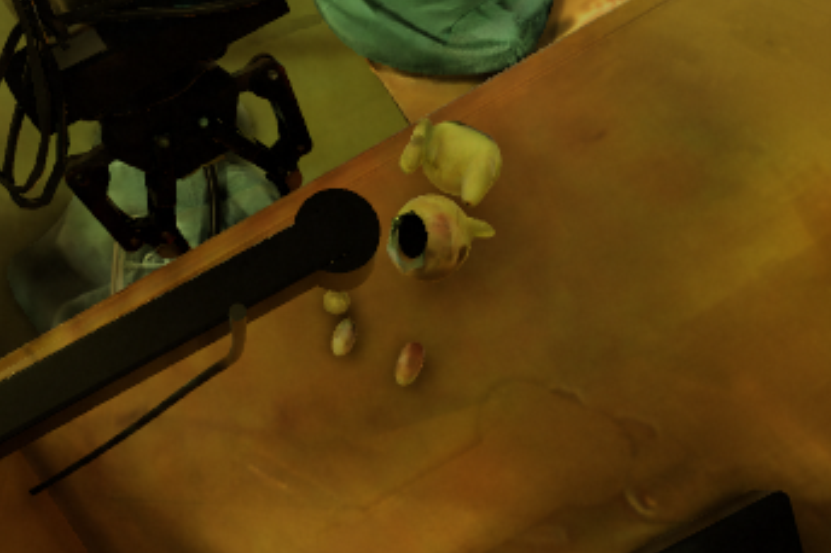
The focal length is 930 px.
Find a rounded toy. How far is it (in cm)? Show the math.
Position in the image: (436, 148)
Opposite edges: (412, 135), (497, 181)
Size in the image = √((497 − 412)² + (181 − 135)²) = 97 px
Physical size ≈ 4.9 cm
Depth = focal length × physical size ÷ size in the image = 930 × 4.9 ÷ 97 = 47.0 cm
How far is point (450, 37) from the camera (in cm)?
86.9
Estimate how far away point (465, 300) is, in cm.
54.0
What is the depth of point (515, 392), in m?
0.542
